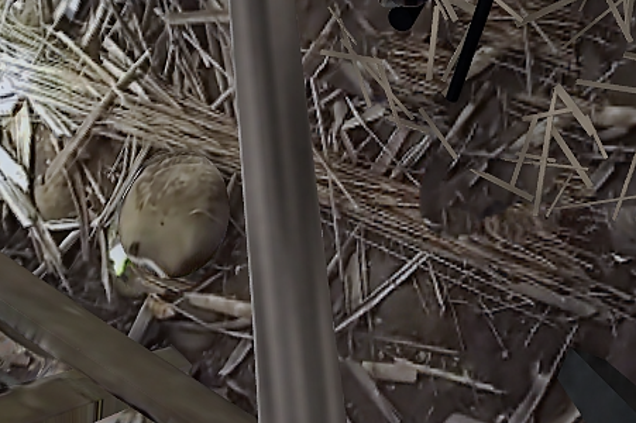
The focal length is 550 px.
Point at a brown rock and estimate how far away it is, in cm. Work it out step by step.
Pixel: (193, 219)
Opposite edges: (161, 277), (186, 151)
Span in pixels = √((186 − 161)² + (277 − 151)²) = 128 px
Real span ≈ 17.6 cm
Distance = focal length × real span / span in pixels = 550 × 17.6 / 128 = 75.6 cm
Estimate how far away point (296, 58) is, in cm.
8.4
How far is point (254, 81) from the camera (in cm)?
8.2
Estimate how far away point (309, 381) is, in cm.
8.1
